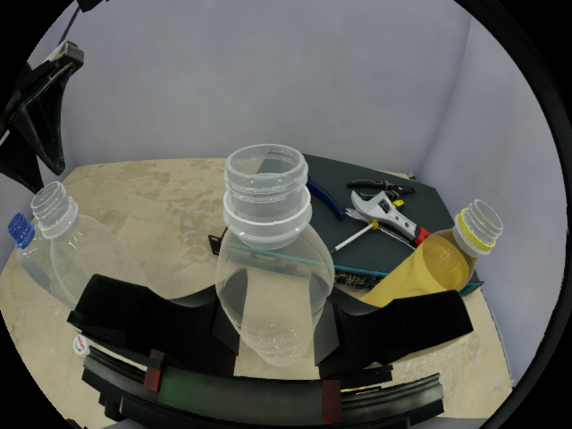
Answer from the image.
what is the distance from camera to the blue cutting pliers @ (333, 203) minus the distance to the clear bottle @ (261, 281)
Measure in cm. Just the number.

24.9

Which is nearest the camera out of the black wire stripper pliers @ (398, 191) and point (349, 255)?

point (349, 255)

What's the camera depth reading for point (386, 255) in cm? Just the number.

27.4

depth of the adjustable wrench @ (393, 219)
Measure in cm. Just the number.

28.5

